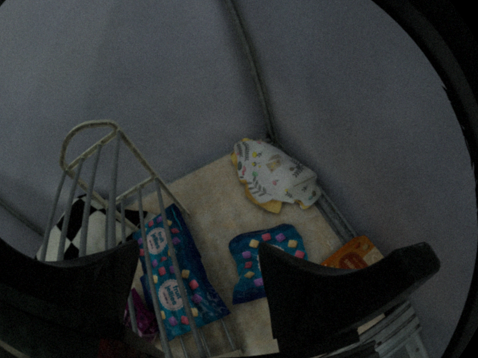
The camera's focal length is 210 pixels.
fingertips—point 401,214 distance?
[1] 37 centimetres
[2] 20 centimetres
1

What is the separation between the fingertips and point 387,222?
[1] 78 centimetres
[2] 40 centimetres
2

